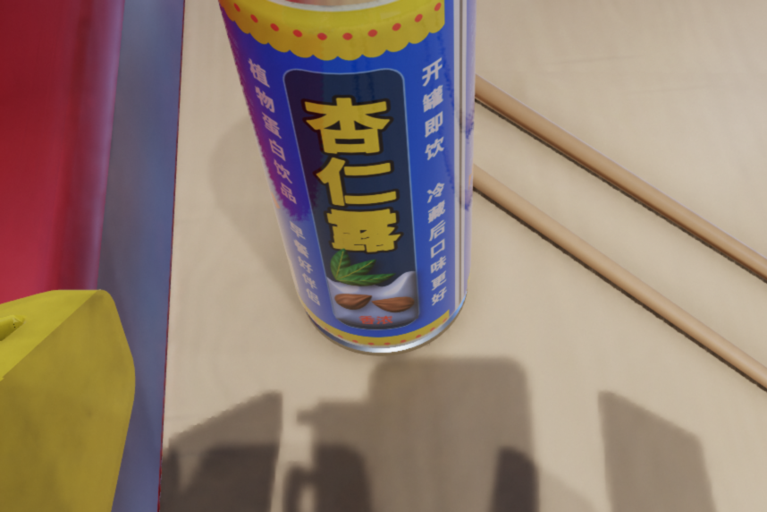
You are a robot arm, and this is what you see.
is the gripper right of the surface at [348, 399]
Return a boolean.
True
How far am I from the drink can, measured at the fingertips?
12.5 centimetres.
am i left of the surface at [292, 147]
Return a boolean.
False
